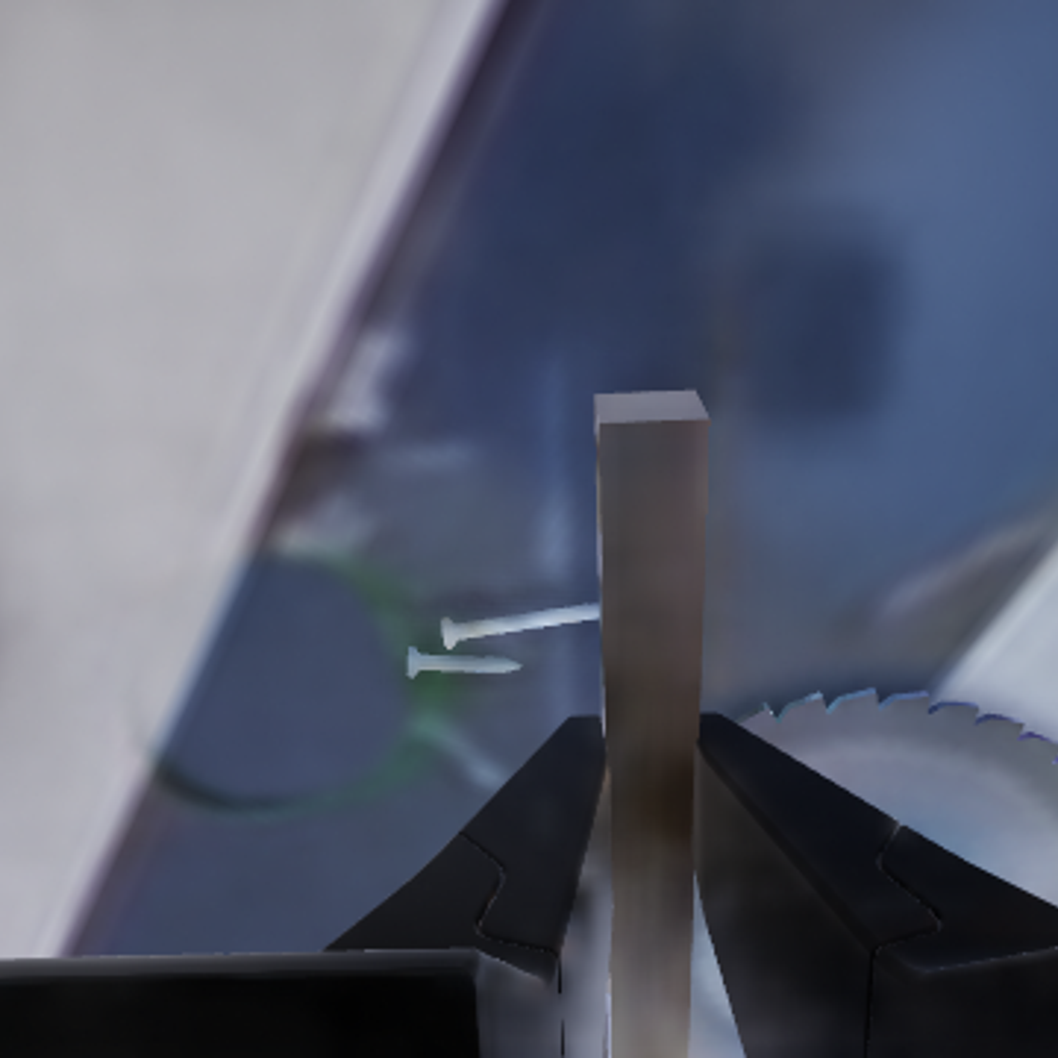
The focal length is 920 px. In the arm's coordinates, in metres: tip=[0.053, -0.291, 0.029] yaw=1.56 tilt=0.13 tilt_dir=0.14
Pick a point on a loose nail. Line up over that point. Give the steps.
Loose nail: at (471, 630)
Where the gripper would land: (603, 571)
Gap right in the image ≈ -0.022 m
Gap up in the image ≈ -0.008 m
Image right, in the arm's axes = (cos(yaw), sin(yaw)) = (cos(1.56), sin(1.56)) = (0.011, 1.000)
Image up, in the arm's axes = (-sin(yaw), cos(yaw)) = (-1.000, 0.011)
Move = gap right × image right + gap up × image up = -0.022 × (0.011, 1.000) + (-0.008) × (-1.000, 0.011) = (0.008, -0.022) m
Target = tip + move = (0.053, -0.291) + (0.008, -0.022) = (0.061, -0.313) m
Length of the move = √(0.008² + (-0.022)²) = 0.023 m
Lined up to begin with (within 0.02 m)? 0.023 ≥ 0.02, so no
